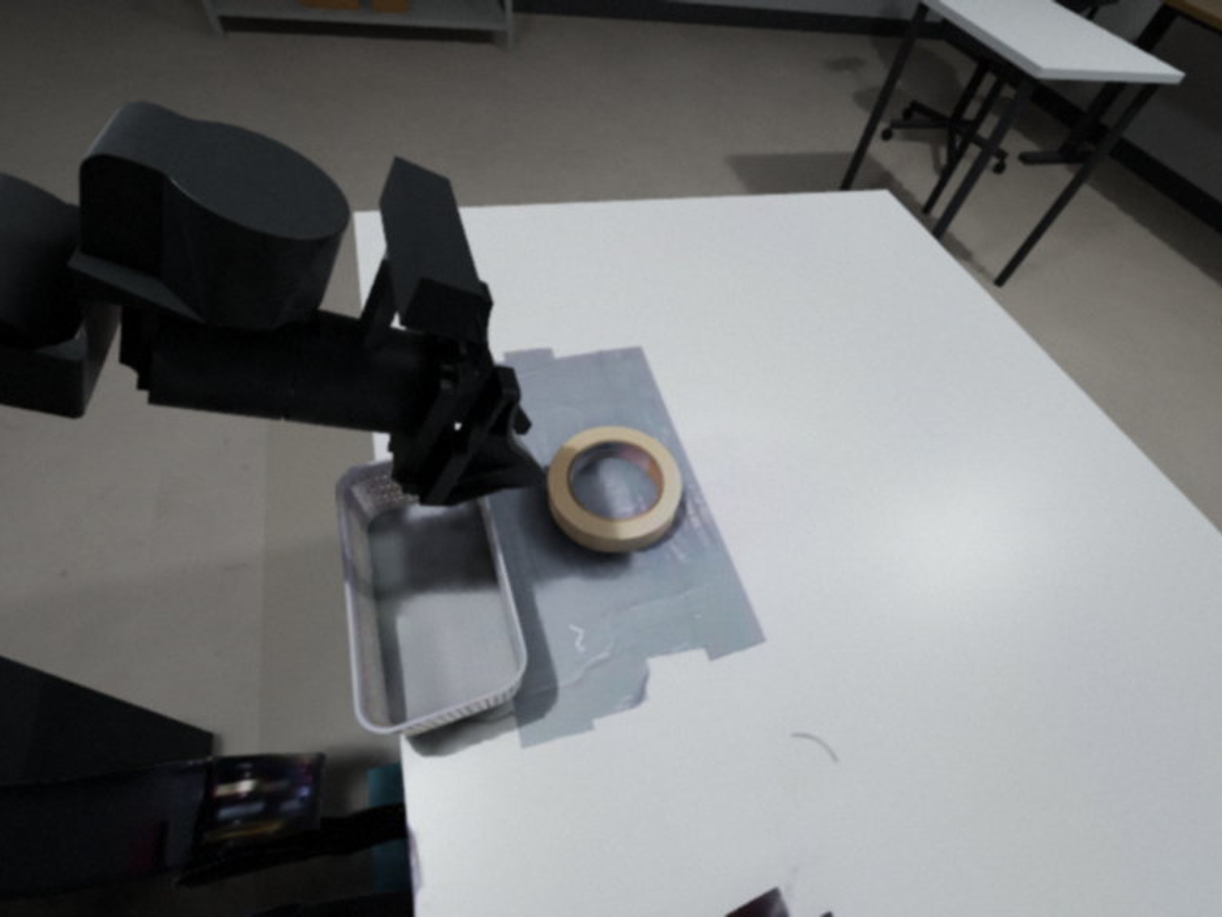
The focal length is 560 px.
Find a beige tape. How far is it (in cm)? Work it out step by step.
Pixel: (610, 443)
Edges: (548, 489), (681, 489)
Span in the image = 681 - 548 = 133 px
True span: about 10.7 cm
Depth = focal length * true span / span in the image = 560 * 10.7 / 133 = 45.1 cm
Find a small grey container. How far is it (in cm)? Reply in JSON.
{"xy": [449, 647], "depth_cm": 38.2}
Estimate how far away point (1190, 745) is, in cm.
42.9
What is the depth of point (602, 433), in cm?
48.2
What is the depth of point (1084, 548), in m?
0.525
